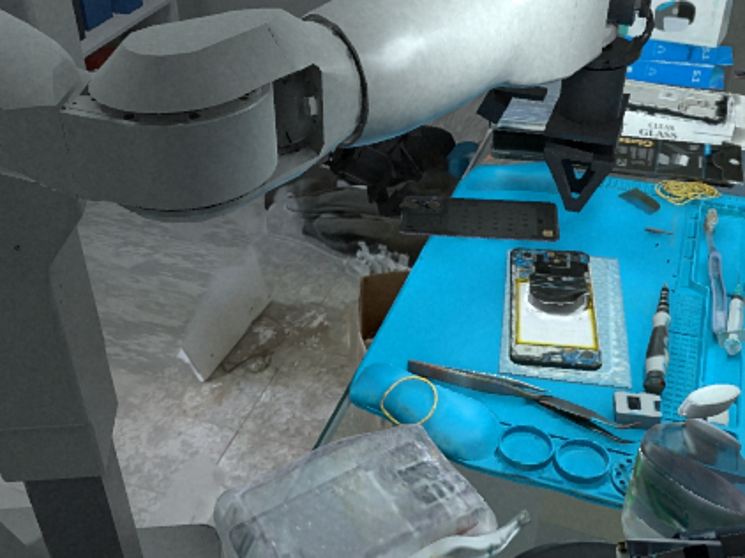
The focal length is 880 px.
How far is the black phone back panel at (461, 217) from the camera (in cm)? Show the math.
Physical size ≈ 16.8 cm
Edges: (400, 214), (559, 222)
Size in the image = sqrt((559 - 400)^2 + (222 - 214)^2) = 159 px
Distance = focal length * physical size / size in the image = 880 * 16.8 / 159 = 93.0 cm
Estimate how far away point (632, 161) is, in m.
1.02
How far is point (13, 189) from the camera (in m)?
1.03
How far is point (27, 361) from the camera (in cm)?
118.7
